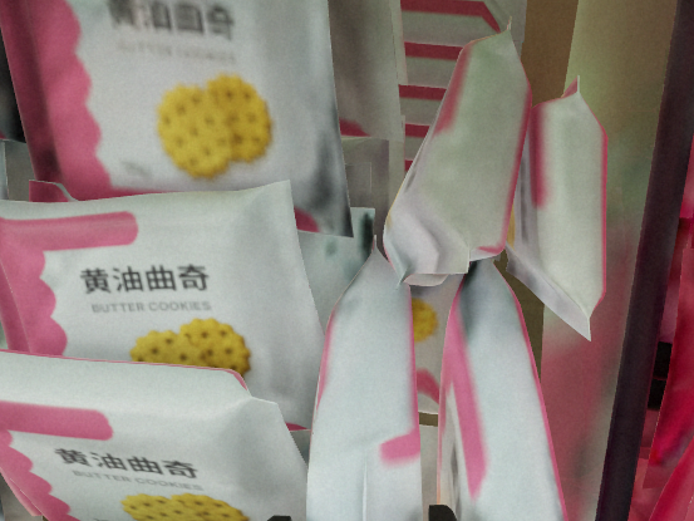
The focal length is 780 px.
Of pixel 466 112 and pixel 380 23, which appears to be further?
pixel 380 23

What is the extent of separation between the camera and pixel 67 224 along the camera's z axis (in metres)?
0.156

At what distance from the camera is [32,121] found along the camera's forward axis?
6.70 inches

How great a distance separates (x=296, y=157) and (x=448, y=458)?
0.063m

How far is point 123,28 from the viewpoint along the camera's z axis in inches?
5.86

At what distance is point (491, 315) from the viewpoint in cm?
13.0

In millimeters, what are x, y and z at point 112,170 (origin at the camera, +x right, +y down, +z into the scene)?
(-48, -19, 164)

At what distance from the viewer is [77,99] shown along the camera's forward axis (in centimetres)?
15.9

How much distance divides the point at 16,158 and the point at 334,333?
0.093 m

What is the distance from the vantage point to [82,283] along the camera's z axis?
158mm

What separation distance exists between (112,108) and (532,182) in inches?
3.46

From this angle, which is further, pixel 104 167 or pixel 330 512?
pixel 104 167

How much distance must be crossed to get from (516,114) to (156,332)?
84 millimetres

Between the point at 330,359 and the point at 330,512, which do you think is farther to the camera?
the point at 330,359

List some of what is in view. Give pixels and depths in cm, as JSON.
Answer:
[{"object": "butter cookie packet", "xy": [364, 510], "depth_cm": 11.2}]

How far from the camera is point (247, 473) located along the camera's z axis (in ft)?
0.461

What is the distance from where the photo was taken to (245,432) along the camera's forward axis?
0.439ft

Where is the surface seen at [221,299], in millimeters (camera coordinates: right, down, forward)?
(-23, 7, 151)
